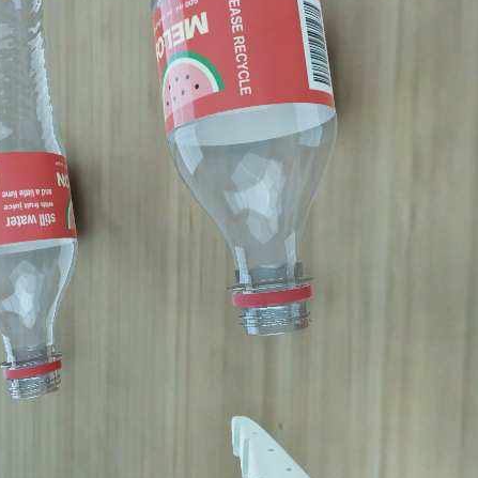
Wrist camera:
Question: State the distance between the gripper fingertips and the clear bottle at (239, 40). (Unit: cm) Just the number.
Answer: 12.7

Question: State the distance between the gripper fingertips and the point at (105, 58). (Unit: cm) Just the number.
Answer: 20.0

